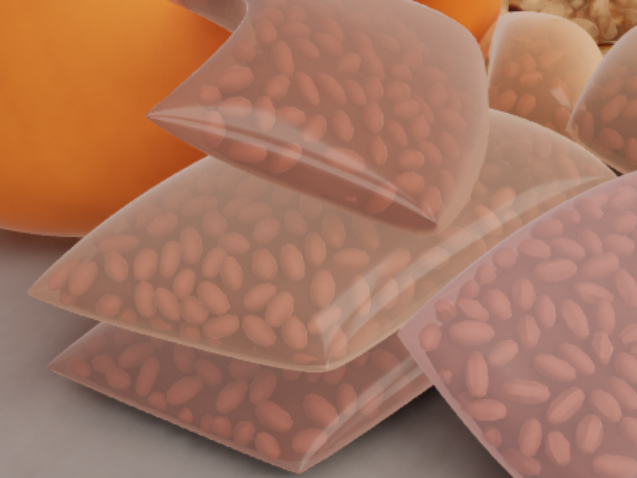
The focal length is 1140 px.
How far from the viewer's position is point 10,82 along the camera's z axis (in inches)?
19.18

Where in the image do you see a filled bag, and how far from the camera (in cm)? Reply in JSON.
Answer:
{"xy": [398, 160], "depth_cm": 38.9}

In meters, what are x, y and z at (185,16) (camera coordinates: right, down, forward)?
(-0.055, -0.092, 0.470)

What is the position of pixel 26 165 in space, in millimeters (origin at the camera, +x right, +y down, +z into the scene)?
(-130, -33, 515)

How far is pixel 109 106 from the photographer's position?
490 millimetres

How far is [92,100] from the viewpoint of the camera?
489mm

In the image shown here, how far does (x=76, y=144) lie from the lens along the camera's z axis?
0.503 meters

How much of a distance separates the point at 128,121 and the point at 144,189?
0.035 meters

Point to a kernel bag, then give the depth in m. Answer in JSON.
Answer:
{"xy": [584, 389], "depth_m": 0.367}

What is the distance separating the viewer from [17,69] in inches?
18.99

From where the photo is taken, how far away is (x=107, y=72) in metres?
0.481

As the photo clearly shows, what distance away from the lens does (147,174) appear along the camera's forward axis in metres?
0.511

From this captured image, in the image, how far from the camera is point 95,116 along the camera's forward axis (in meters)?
0.493
